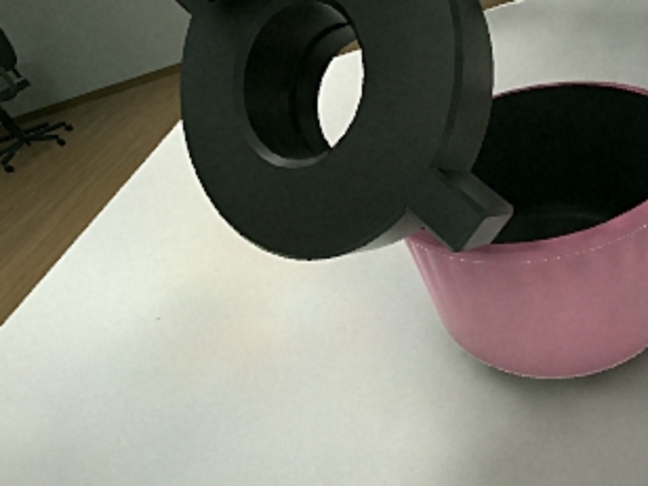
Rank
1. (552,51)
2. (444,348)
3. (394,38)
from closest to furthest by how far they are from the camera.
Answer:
(394,38)
(444,348)
(552,51)

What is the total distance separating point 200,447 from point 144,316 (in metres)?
0.092

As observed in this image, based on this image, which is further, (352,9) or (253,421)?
(253,421)

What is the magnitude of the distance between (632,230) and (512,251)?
2.6 centimetres

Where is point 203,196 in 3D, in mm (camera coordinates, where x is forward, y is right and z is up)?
(329, -75, 31)

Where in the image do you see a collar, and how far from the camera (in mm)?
[392, 169], 79 mm

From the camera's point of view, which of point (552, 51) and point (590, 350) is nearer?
point (590, 350)

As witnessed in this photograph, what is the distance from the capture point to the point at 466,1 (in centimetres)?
7.4

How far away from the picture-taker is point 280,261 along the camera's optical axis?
0.774ft

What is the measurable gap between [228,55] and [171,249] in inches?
7.95

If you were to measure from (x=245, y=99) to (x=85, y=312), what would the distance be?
207mm

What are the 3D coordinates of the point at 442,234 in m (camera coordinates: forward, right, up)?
(0.075, 0.019, 0.001)

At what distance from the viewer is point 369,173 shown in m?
0.082

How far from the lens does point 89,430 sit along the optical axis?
202 millimetres

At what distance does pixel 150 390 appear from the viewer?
0.204m

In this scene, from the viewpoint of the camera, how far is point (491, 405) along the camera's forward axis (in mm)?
136

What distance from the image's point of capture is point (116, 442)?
0.625 feet

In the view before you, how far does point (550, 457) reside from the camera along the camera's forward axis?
0.119 meters
